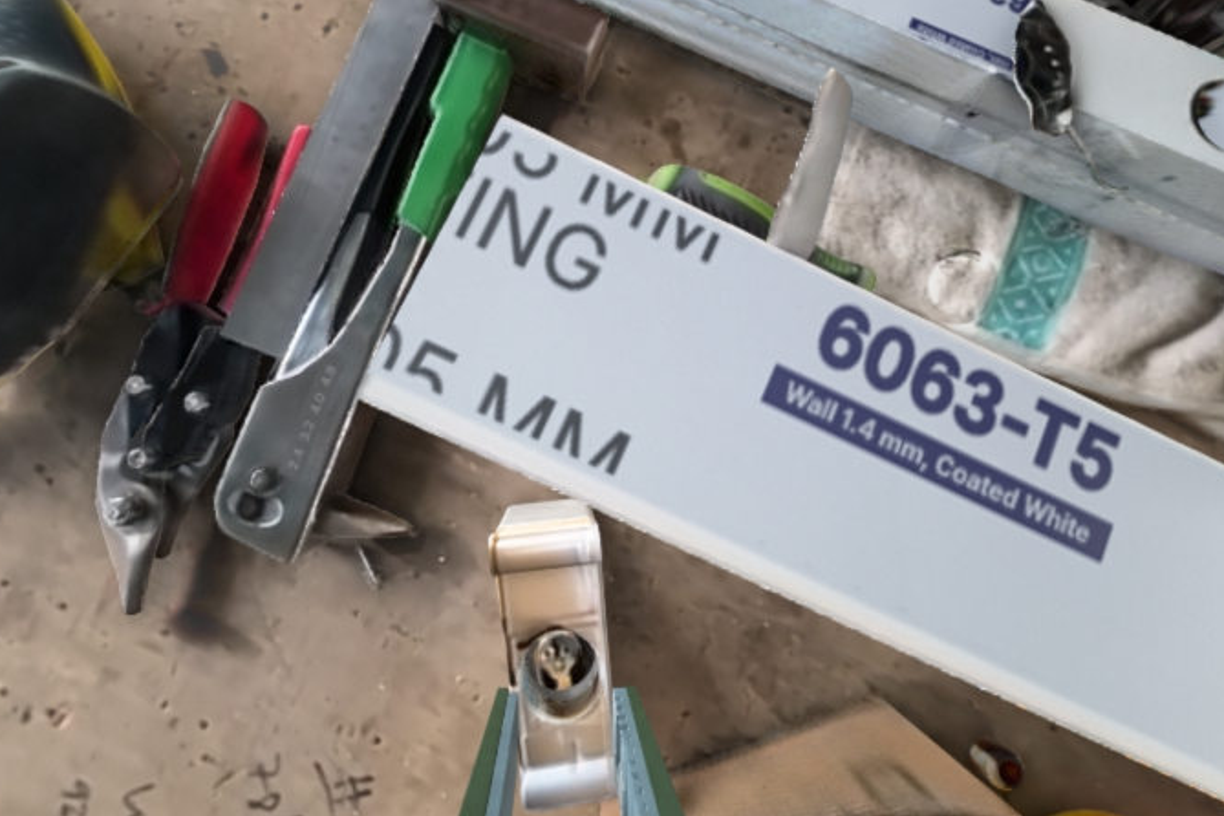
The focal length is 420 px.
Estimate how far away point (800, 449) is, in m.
0.07
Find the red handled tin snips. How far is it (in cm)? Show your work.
Pixel: (165, 460)
Edges: (126, 614), (255, 108)
Span in the image = √((255 - 126)² + (614 - 108)²) = 522 px
Actual span ≈ 23.5 cm
Distance from the camera = focal length × actual span / span in the image = 420 × 23.5 / 522 = 18.9 cm
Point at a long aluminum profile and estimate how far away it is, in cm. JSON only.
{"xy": [674, 361], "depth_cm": 6.7}
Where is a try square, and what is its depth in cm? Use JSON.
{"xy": [355, 116], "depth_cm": 19.0}
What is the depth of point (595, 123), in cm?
21.9
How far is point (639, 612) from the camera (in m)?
0.20
